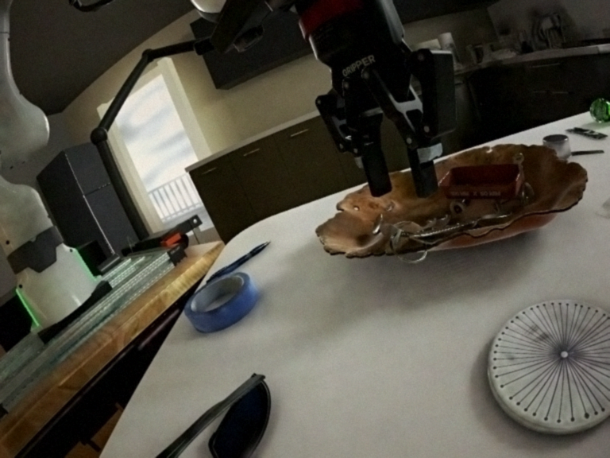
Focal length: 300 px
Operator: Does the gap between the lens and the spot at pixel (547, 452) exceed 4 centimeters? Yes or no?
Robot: yes
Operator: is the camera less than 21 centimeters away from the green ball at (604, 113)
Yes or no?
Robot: no
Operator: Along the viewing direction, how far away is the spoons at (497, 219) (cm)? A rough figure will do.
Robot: The spoons at (497, 219) sits about 24 centimeters away.
